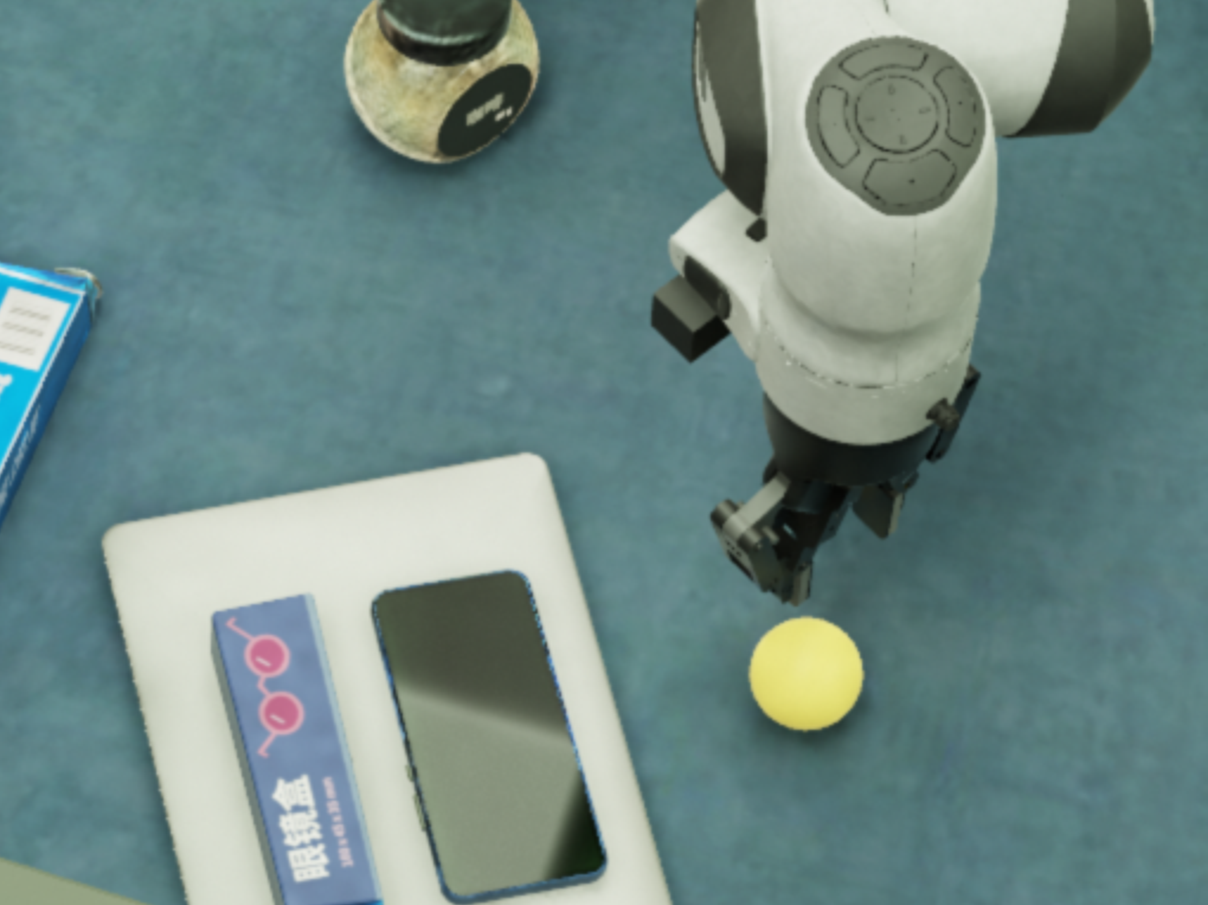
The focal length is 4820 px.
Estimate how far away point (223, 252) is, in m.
2.325
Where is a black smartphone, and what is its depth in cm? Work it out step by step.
Pixel: (493, 742)
Opposite edges: (407, 759), (568, 714)
Size in the image = sqrt((568 - 407)^2 + (759 - 714)^2) = 167 px
True size ≈ 7.7 cm
Depth = focal length * true size / size in the image = 4820 * 7.7 / 167 = 222.2 cm
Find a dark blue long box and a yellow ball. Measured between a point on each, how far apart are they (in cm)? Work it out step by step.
Dark blue long box: pixel (325, 858), depth ≈ 210.8 cm
Yellow ball: pixel (818, 664), depth ≈ 215.8 cm
Offset across the image ≈ 23.6 cm
Depth offset = 215.8 - 210.8 = 5.0 cm
Straight-line distance = sqrt(offset across the image^2 + depth offset^2) = sqrt(23.6^2 + 5.0^2) = 24.1 cm
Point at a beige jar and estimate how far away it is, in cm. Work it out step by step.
Pixel: (472, 112)
Opposite edges: (345, 80), (534, 80)
Size in the image = 534 - 345 = 189 px
True size ≈ 9.1 cm
Depth = focal length * true size / size in the image = 4820 * 9.1 / 189 = 232.1 cm
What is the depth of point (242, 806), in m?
2.161
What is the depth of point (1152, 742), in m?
2.194
